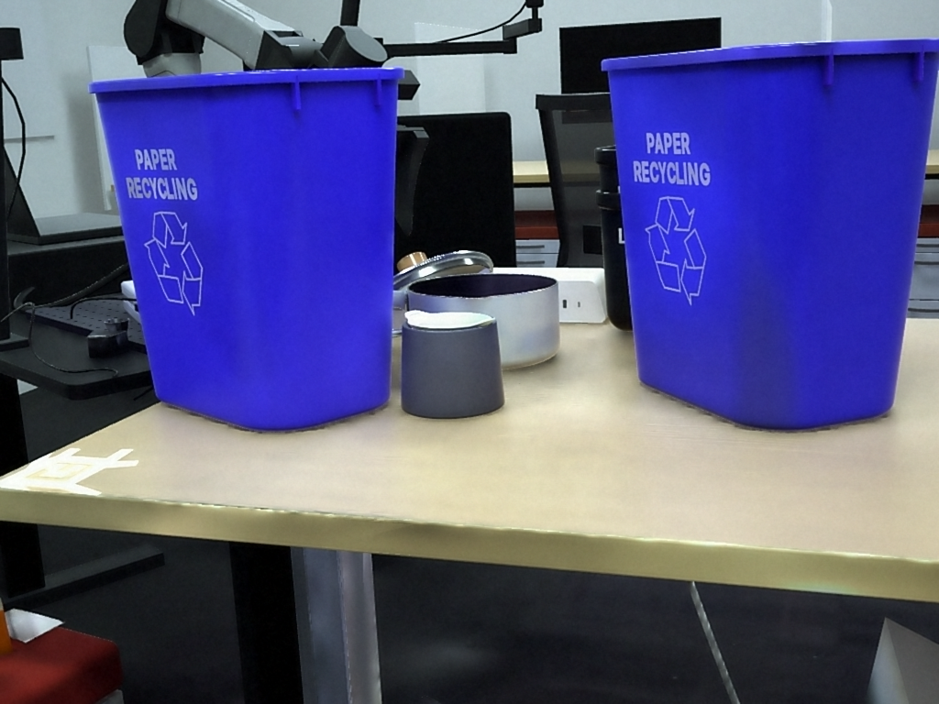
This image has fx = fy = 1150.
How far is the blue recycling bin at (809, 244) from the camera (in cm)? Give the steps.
Actual span ≈ 30.5 cm
Opposite edges: (769, 44), (791, 430)
Apparent span = sqrt((791 - 769)^2 + (430 - 44)^2) = 387 px
Distance from the camera = focal length * actual span / apparent span = 1150 * 30.5 / 387 = 90.6 cm
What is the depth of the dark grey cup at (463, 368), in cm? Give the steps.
Actual span ≈ 9.0 cm
Opposite edges: (401, 370), (501, 368)
Apparent span = sqrt((501 - 401)^2 + (370 - 368)^2) = 100 px
Distance from the camera = focal length * actual span / apparent span = 1150 * 9.0 / 100 = 103.5 cm
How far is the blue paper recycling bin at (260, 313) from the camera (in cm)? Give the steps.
Actual span ≈ 30.6 cm
Opposite edges: (246, 71), (254, 430)
Apparent span = sqrt((254 - 246)^2 + (430 - 71)^2) = 359 px
Distance from the camera = focal length * actual span / apparent span = 1150 * 30.6 / 359 = 98.0 cm
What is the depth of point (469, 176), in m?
2.91
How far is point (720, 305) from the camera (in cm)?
94.0
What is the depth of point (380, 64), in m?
1.36
